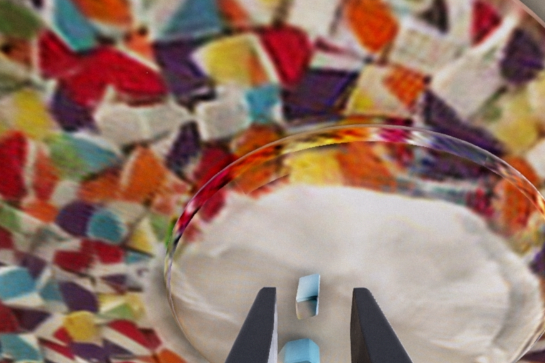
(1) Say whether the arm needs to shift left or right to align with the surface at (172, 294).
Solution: Left.
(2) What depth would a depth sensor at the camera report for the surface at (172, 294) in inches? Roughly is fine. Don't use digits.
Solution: Six inches.
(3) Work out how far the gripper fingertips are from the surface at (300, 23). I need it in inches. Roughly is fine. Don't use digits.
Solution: Two inches.
